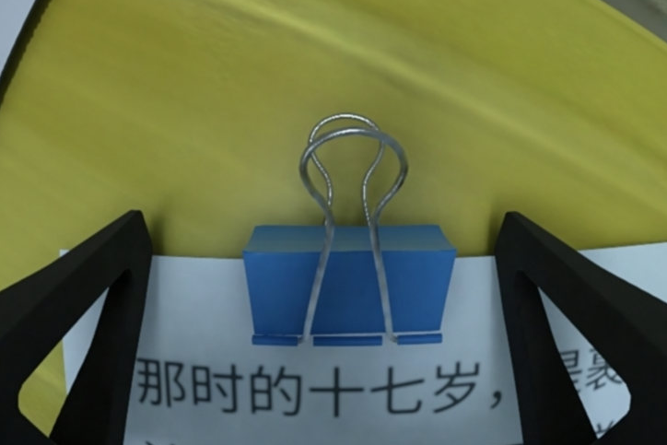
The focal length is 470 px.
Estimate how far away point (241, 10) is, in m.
0.14
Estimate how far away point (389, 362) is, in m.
0.12
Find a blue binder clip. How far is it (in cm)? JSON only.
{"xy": [413, 270], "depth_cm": 10.6}
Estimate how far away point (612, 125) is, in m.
0.13
